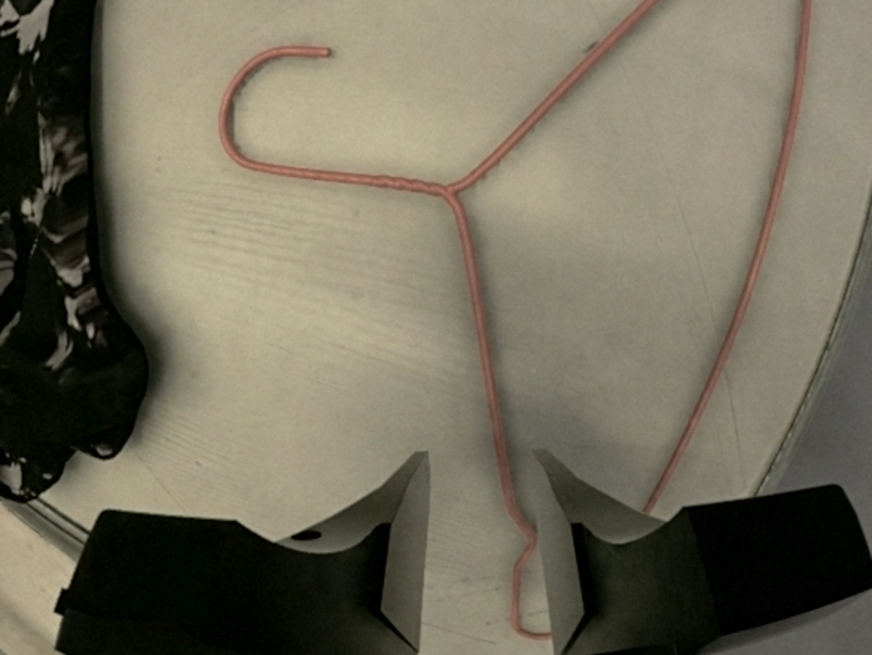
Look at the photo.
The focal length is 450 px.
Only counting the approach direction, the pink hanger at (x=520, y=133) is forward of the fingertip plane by 3.1 inches.
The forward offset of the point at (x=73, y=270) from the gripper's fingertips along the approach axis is 1.8 inches.
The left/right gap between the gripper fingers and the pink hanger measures 0.7 inches right.
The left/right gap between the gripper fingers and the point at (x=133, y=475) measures 7.7 inches left.
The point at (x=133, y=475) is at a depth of 8.1 inches.
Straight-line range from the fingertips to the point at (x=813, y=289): 6.3 inches.
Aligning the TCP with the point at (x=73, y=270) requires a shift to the left.
